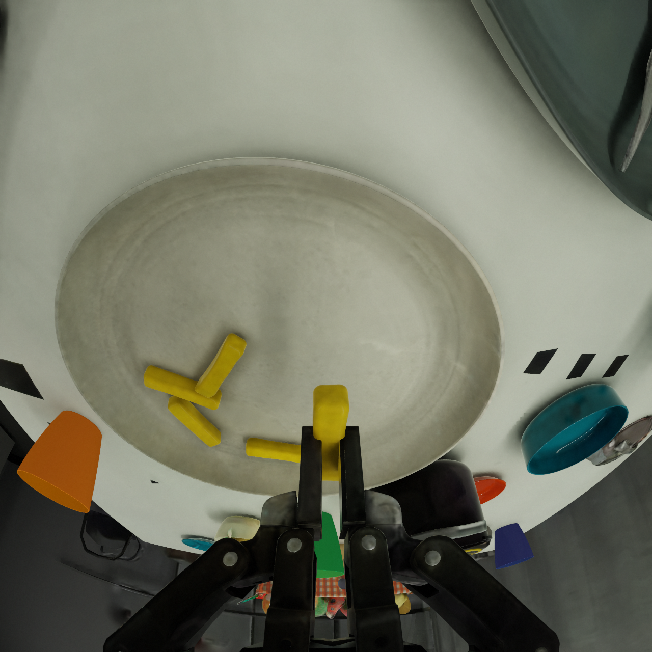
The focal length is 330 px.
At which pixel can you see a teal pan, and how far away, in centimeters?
(587, 431), 26.1 centimeters

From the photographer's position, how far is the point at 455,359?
184mm

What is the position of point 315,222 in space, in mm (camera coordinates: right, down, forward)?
(-5, -45, 139)

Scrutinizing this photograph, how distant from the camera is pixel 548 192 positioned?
12.9 cm

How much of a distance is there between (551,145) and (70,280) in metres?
0.235

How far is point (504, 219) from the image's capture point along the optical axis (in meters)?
0.140

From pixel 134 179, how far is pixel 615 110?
23.4 cm

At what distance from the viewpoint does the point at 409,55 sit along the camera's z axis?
0.316ft

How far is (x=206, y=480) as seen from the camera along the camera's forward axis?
0.236 m

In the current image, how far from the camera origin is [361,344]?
183 mm

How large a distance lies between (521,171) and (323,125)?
0.092 metres

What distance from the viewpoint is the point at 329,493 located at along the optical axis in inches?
9.66

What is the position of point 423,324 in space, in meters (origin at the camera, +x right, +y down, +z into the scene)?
(0.053, -0.001, 0.176)

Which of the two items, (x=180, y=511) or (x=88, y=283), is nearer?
(x=88, y=283)

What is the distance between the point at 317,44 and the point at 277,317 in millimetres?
129

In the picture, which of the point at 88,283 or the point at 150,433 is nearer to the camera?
the point at 88,283

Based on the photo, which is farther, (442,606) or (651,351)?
(651,351)

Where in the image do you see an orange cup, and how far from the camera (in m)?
(66, 477), 0.196 m

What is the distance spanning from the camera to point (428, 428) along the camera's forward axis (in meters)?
0.217

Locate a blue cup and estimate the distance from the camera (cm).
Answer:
(507, 555), 44.2 cm
